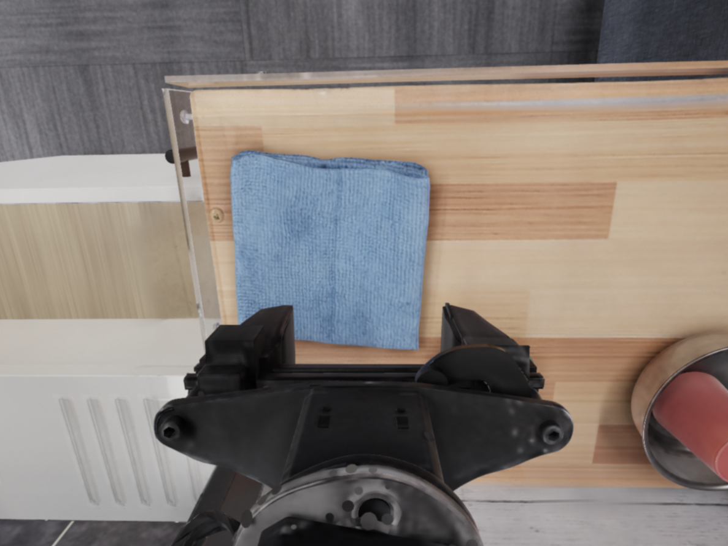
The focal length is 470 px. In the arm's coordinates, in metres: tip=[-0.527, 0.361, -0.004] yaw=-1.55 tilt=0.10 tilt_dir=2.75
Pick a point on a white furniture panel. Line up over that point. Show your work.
White furniture panel: pixel (45, 187)
Going straight down, the gripper lands at: (375, 264)
Offset right in the picture ≈ -0.276 m
Offset up in the picture ≈ 0.024 m
Picture right, in the arm's axes = (cos(yaw), sin(yaw)) = (cos(-1.55), sin(-1.55)) = (0.021, -1.000)
Picture up, in the arm's axes = (-sin(yaw), cos(yaw)) = (1.000, 0.021)
Move = offset right × picture right + offset up × picture up = -0.276 × (0.021, -1.000) + 0.024 × (1.000, 0.021) = (0.018, 0.277) m
New position = tip + move = (-0.527, 0.361) + (0.018, 0.277) = (-0.509, 0.638) m
Distance to move = √(0.018² + 0.277²) = 0.278 m
Lined up before the move (within 0.02 m)? 0.278 ≥ 0.02, so no
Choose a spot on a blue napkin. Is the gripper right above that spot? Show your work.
Blue napkin: pixel (325, 250)
Going straight down, the gripper lands at: (375, 264)
Offset right in the picture ≈ -0.027 m
Offset up in the picture ≈ 0.008 m
Picture right, in the arm's axes = (cos(yaw), sin(yaw)) = (cos(-1.55), sin(-1.55)) = (0.021, -1.000)
Picture up, in the arm's axes = (-sin(yaw), cos(yaw)) = (1.000, 0.021)
Move = offset right × picture right + offset up × picture up = -0.027 × (0.021, -1.000) + 0.008 × (1.000, 0.021) = (0.007, 0.027) m
New position = tip + move = (-0.527, 0.361) + (0.007, 0.027) = (-0.520, 0.388) m
Distance to move = √(0.007² + 0.027²) = 0.028 m
Lined up (within 0.02 m)? 0.028 ≥ 0.02, so no
